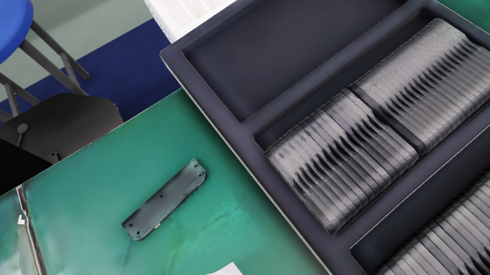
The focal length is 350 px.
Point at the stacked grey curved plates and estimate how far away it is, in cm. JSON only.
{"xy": [358, 151], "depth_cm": 25.3}
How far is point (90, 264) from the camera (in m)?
0.268
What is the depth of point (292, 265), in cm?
25.1
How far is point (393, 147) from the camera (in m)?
0.252
